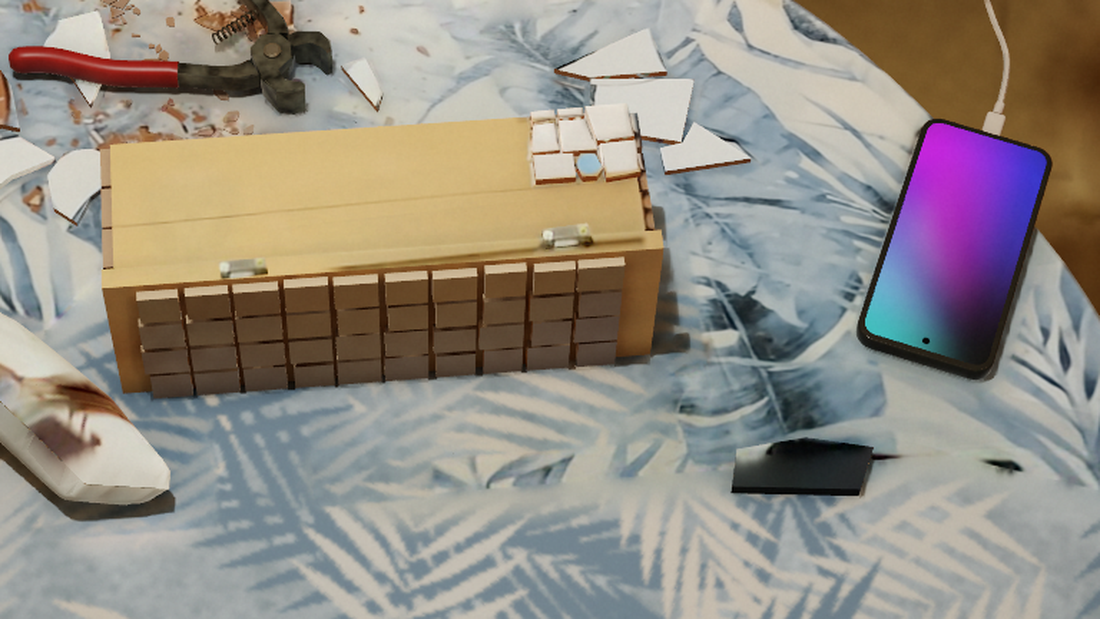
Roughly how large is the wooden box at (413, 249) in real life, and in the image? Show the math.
Actual size ≈ 28.2 cm
Endpoints: (101, 275), (661, 230)
Apparent size = √((661 − 101)² + (275 − 230)²) = 562 px
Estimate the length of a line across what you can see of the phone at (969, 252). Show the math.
Actual size ≈ 7.5 cm
Endpoints: (889, 227), (1020, 268)
Apparent size = √((1020 − 889)² + (268 − 227)²) = 137 px
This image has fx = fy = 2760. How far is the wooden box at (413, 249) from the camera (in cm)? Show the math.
Distance from the camera = focal length × actual size / apparent size = 2760 × 28.2 / 562 = 138.5 cm
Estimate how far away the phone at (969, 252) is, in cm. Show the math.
Distance from the camera = focal length × actual size / apparent size = 2760 × 7.5 / 137 = 151.1 cm
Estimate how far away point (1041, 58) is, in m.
2.506
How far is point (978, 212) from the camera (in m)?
1.529
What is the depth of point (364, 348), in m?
1.440
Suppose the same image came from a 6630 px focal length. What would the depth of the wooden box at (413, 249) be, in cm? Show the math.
Distance from the camera = focal length × actual size / apparent size = 6630 × 28.2 / 562 = 332.7 cm
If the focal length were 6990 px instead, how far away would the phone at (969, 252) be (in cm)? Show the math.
Distance from the camera = focal length × actual size / apparent size = 6990 × 7.5 / 137 = 382.7 cm
